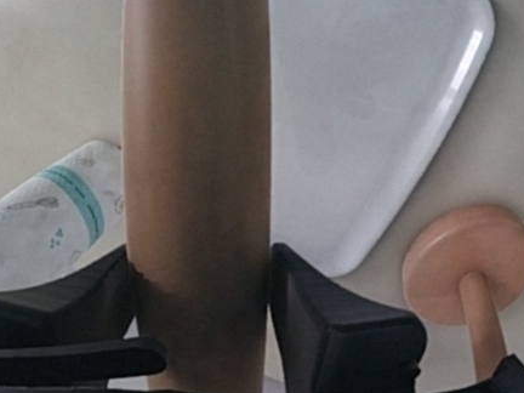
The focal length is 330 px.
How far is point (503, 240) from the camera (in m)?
0.19
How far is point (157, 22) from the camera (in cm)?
8.4
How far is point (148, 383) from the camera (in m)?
0.11
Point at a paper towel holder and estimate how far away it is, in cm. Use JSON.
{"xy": [463, 251], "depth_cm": 20.9}
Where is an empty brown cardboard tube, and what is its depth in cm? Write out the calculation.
Pixel: (222, 223)
Endpoints: (121, 157), (271, 157)
Span in the image = 271 - 121 = 150 px
Physical span ~ 4.5 cm
Depth = focal length * physical span / span in the image = 330 * 4.5 / 150 = 9.9 cm
